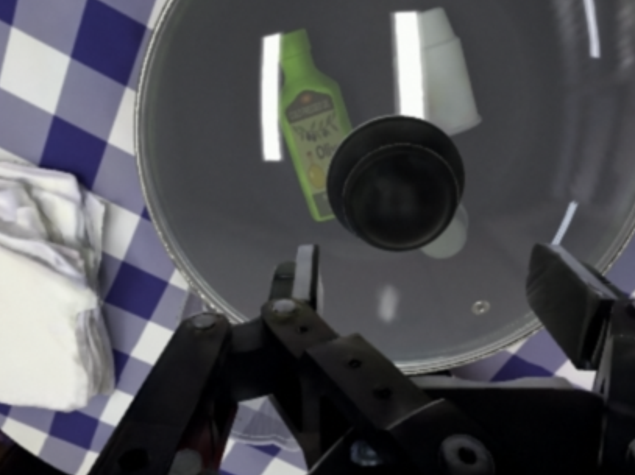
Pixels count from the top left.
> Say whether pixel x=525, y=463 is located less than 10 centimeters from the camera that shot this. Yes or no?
yes
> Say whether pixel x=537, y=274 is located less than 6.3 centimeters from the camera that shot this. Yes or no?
no
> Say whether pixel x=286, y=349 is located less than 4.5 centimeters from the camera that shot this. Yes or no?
no
